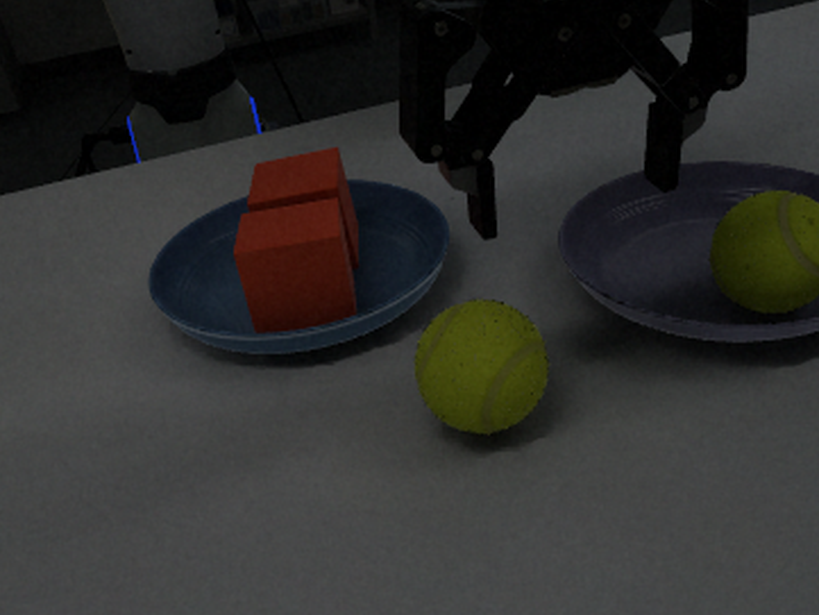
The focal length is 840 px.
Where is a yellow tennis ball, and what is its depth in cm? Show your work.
Pixel: (500, 380)
Opposite edges: (415, 376), (548, 354)
Apparent size = √((548 - 415)² + (376 - 354)²) = 135 px
Physical size ≈ 6.6 cm
Distance = focal length × physical size / apparent size = 840 × 6.6 / 135 = 41.1 cm
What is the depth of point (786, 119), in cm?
69.4
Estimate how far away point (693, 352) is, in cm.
46.9
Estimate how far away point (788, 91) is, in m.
0.74
